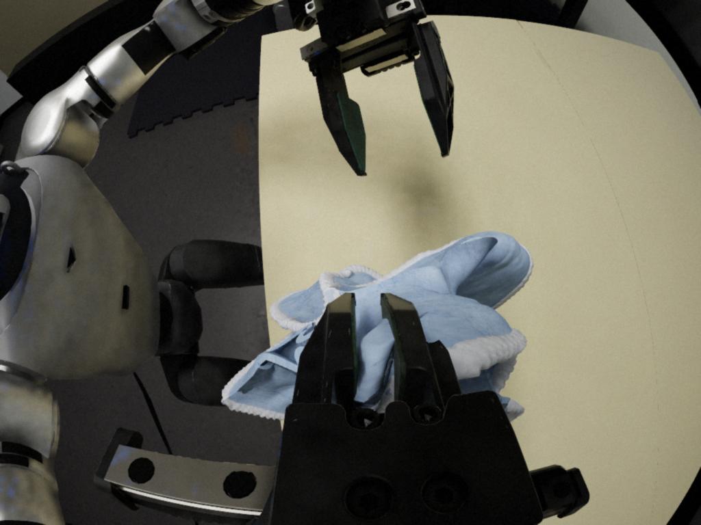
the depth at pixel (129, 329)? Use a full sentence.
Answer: The distance between the lens and pixel (129, 329) is 0.31m.
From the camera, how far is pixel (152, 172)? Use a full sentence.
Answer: The distance from the camera to pixel (152, 172) is 1.42m.
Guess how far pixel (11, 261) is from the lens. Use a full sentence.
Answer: From the look of it, pixel (11, 261) is 0.16m from the camera.
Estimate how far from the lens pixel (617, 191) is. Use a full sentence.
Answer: The distance between the lens and pixel (617, 191) is 0.44m.
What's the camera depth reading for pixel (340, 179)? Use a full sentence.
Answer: The depth of pixel (340, 179) is 0.47m.
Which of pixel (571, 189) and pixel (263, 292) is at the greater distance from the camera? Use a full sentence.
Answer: Of the pair pixel (571, 189) and pixel (263, 292), the one farther out is pixel (263, 292).
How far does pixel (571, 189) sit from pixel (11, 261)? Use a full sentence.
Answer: Measured point to point, pixel (11, 261) and pixel (571, 189) are 0.70m apart.
